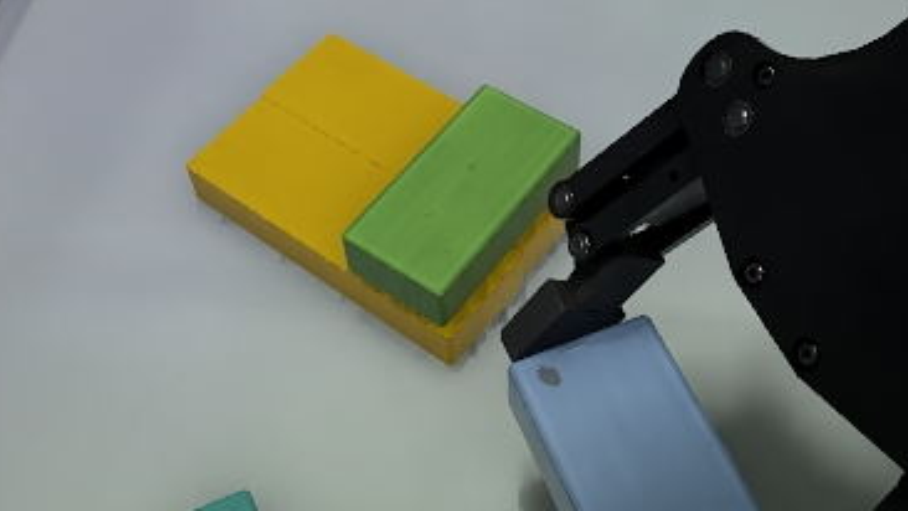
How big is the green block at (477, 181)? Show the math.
True size ≈ 6.2 cm
Endpoints: (383, 292), (538, 109)
Size in pixels = sqrt((538 - 383)^2 + (292 - 109)^2) = 240 px
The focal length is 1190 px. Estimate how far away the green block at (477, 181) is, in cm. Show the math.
Depth = focal length * true size / size in pixels = 1190 * 6.2 / 240 = 30.7 cm
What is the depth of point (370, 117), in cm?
32.7
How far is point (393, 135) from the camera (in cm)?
32.2
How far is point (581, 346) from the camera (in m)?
0.232
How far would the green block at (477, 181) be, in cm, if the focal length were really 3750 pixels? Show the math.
Depth = focal length * true size / size in pixels = 3750 * 6.2 / 240 = 96.9 cm
